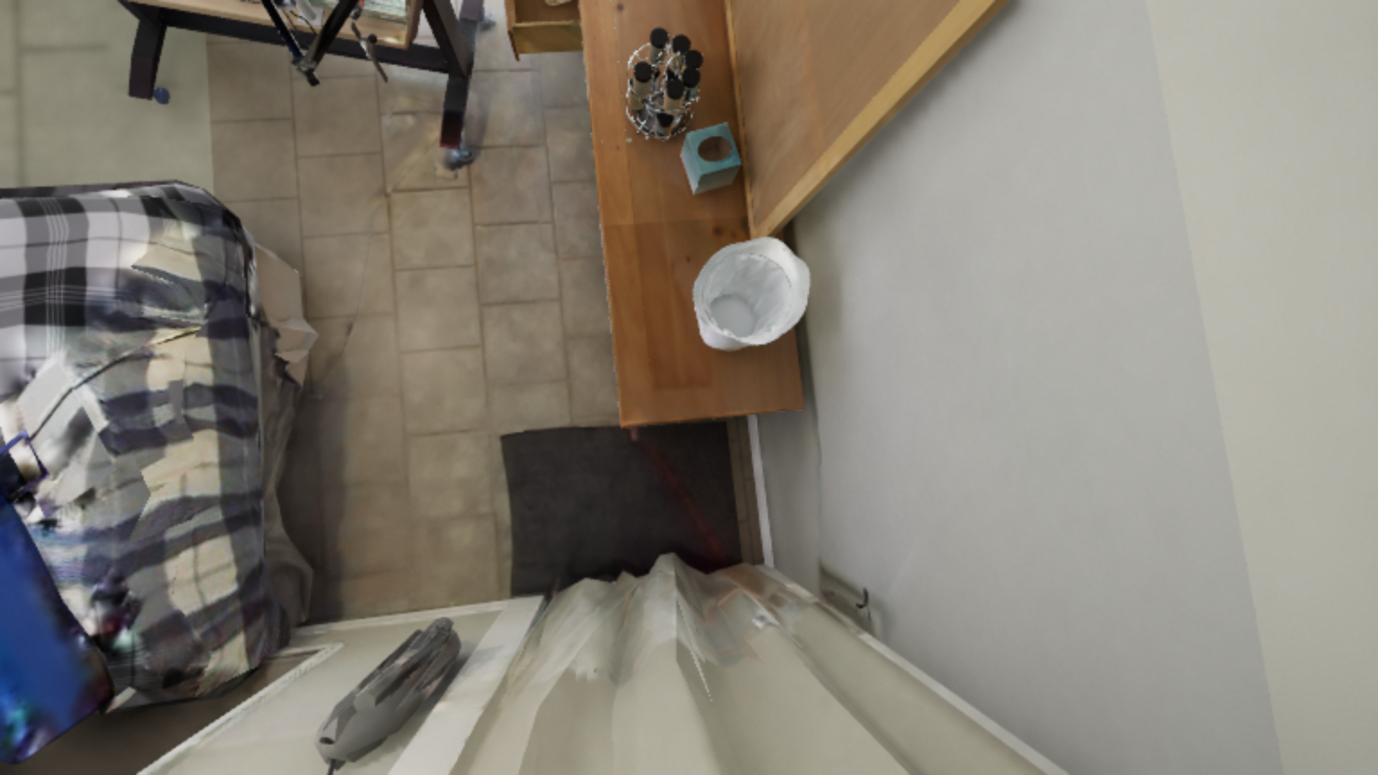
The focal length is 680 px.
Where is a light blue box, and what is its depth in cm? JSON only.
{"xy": [713, 165], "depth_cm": 167.6}
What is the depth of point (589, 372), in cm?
259.2
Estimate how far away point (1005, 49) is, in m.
0.871
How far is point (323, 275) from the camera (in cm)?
251.6
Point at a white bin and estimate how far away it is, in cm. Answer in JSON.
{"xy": [777, 287], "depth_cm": 158.1}
